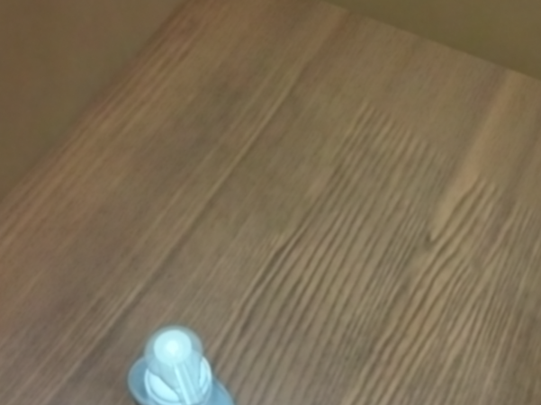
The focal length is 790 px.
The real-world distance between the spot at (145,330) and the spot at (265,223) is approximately 0.152 meters.
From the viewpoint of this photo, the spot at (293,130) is 0.823 meters away.
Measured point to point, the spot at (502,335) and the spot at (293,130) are 0.299 meters apart.
